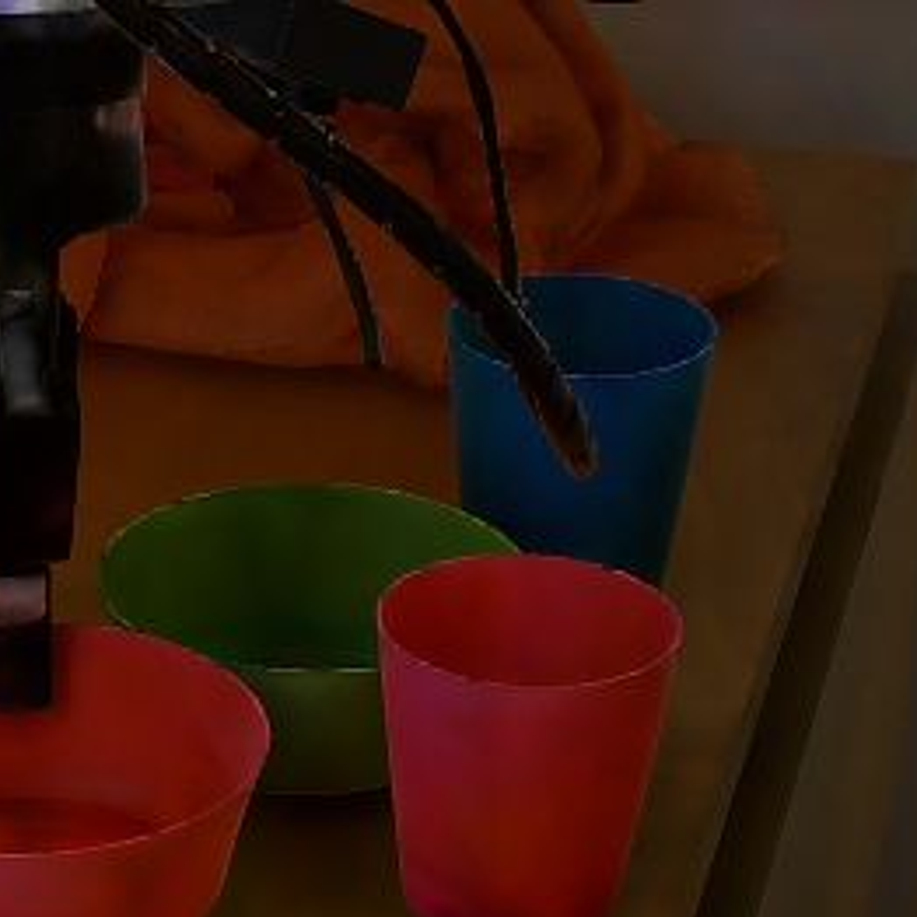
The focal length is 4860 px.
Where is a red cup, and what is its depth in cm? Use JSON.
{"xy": [516, 813], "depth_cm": 120.3}
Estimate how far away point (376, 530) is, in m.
1.370
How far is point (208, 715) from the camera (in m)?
1.256
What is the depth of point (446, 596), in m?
1.248
